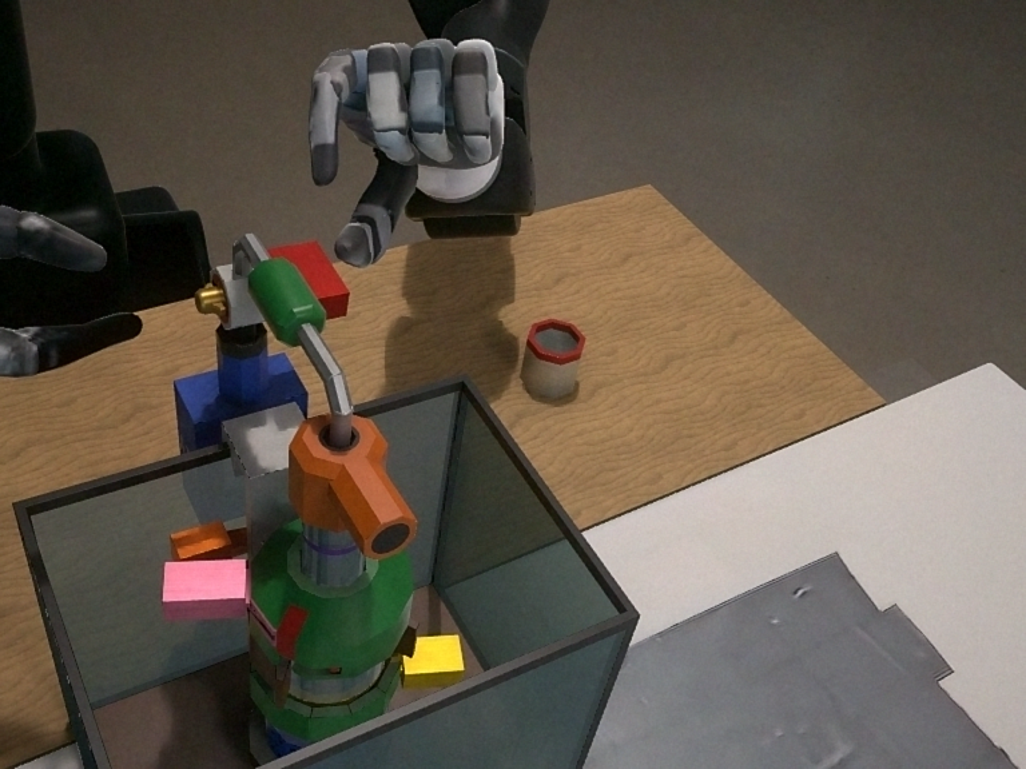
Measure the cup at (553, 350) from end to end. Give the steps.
Physical size ~ 5.0 cm
Endpoints: (542, 395), (561, 320)
Apparent size = sqrt((561 - 542)**2 + (395 - 320)**2) = 77 px
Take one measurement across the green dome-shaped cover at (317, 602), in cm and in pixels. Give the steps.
Physical size ~ 6.3 cm
Endpoints: (249, 582), (405, 629)
Apparent size = sqrt((405 - 249)**2 + (629 - 582)**2) = 163 px
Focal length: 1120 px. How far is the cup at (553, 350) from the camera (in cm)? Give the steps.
Distance = focal length * physical size / apparent size = 1120 * 5.0 / 77 = 72.7 cm
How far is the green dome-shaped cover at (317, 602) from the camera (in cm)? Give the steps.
Distance = focal length * physical size / apparent size = 1120 * 6.3 / 163 = 43.3 cm
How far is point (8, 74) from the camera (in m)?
0.826
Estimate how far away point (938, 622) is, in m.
0.644
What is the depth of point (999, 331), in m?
2.122
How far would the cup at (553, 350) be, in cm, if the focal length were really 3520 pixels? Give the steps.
Distance = focal length * physical size / apparent size = 3520 * 5.0 / 77 = 228.6 cm
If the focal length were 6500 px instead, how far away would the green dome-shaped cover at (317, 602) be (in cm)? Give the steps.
Distance = focal length * physical size / apparent size = 6500 * 6.3 / 163 = 251.2 cm
